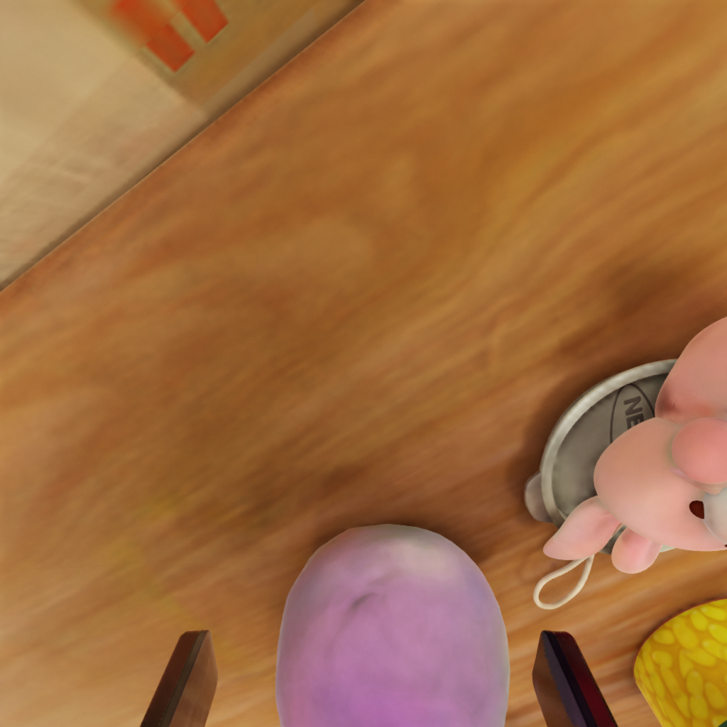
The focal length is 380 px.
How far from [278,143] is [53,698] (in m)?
0.23

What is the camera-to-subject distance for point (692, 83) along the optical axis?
0.281 ft

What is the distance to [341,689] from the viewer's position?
78 millimetres

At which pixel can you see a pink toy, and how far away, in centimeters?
(688,510), 8.1 centimeters

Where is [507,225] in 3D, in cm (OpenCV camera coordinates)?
(3.6, -3.5, 9.6)

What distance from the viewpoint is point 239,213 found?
3.72 inches

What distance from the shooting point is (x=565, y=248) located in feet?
0.32

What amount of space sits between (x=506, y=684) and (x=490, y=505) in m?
0.05

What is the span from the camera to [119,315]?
10.3 cm

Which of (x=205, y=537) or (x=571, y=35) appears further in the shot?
(x=205, y=537)

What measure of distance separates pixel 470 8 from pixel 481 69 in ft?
0.04

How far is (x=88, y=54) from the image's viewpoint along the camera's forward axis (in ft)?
0.26

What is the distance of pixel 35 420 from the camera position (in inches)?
4.47

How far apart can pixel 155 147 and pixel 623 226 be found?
13.6 cm

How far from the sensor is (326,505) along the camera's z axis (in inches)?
4.88

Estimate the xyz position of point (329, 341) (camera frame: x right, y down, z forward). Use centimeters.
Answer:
(-1.0, -0.6, 10.5)
